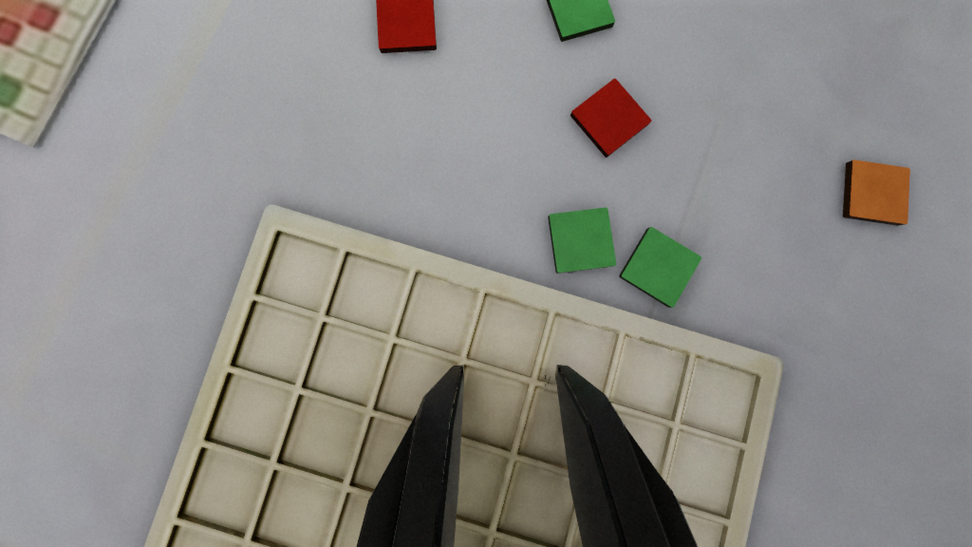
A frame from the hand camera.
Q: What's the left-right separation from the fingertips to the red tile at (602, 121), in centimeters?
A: right by 4.2cm
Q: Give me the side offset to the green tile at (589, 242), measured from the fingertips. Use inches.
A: right by 1.4in
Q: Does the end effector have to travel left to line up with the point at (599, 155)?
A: no
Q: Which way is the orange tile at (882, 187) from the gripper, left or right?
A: right
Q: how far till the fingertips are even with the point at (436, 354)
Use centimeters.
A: 2.2cm
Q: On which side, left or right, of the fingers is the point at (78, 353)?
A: left
